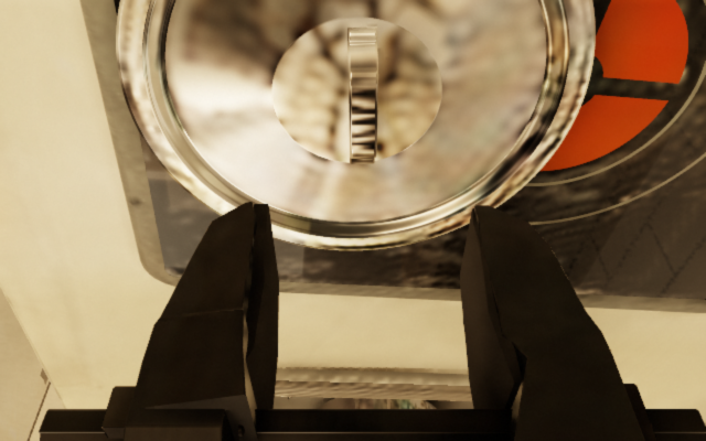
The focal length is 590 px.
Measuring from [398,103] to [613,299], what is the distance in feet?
0.350

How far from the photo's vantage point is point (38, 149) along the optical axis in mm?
145

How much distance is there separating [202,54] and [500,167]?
0.075 meters

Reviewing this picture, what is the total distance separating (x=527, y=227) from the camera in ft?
0.350

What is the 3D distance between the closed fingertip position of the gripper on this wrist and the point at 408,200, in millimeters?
36

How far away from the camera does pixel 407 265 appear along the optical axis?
17.3cm

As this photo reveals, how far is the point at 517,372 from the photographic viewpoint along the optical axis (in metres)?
0.087

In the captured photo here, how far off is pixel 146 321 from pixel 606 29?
0.161 metres

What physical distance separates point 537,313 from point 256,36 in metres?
0.075

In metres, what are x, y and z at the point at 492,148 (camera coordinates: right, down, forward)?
(0.033, -0.017, 0.141)

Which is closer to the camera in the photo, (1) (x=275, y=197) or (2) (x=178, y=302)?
(2) (x=178, y=302)

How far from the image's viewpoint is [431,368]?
0.732 ft

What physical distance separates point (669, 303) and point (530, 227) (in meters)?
0.111

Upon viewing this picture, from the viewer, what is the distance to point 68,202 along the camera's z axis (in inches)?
6.21

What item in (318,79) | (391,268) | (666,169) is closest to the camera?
(318,79)

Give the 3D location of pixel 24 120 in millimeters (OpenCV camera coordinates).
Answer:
(-78, -24, 139)

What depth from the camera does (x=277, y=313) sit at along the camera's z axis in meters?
0.119

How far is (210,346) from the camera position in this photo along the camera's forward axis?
3.31 inches

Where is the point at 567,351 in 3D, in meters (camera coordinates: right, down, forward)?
(0.032, 0.019, 0.087)

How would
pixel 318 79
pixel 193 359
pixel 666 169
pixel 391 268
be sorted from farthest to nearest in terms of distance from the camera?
pixel 391 268, pixel 666 169, pixel 318 79, pixel 193 359

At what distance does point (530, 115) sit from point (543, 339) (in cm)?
6.4

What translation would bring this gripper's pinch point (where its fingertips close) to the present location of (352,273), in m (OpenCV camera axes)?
(-0.004, 0.011, 0.056)

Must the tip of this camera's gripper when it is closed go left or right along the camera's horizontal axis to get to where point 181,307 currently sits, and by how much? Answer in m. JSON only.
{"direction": "left", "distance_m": 0.030}

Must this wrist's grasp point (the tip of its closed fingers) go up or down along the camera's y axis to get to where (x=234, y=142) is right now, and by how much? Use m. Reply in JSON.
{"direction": "up", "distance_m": 0.023}

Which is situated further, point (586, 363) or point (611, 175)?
point (611, 175)

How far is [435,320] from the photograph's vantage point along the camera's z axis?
20.1cm

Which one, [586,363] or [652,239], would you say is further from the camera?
[652,239]
